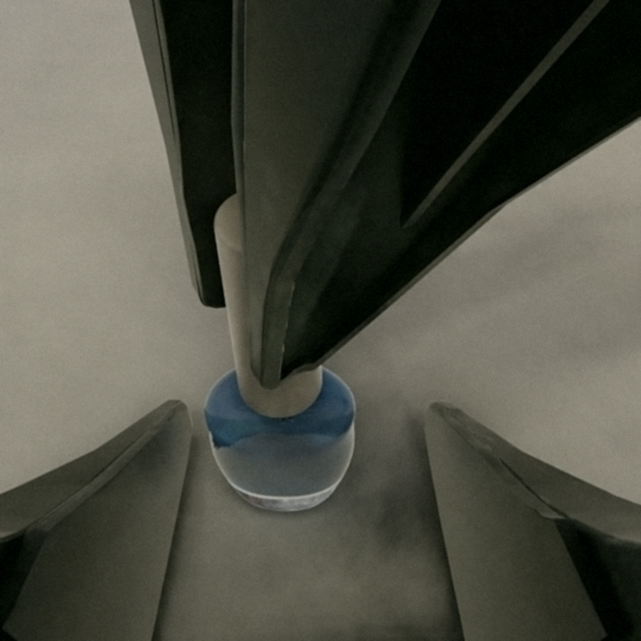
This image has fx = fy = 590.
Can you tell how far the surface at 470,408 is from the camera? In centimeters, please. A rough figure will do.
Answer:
17
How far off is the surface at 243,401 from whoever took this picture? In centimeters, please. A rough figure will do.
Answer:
12
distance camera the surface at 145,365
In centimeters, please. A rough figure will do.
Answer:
18
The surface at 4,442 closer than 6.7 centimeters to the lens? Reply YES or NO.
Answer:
NO
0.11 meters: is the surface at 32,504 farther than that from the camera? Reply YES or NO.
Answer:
NO
